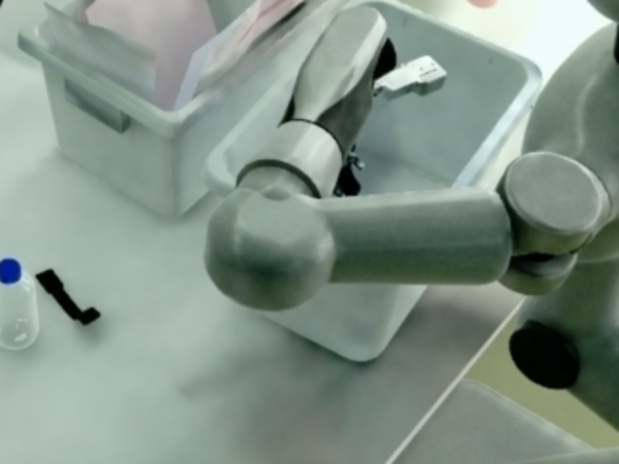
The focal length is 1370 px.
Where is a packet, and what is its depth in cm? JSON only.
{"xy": [86, 44], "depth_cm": 181.0}
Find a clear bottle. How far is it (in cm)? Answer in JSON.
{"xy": [6, 302], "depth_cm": 174.5}
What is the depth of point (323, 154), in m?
1.379
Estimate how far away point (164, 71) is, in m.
2.052
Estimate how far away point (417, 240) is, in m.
1.336
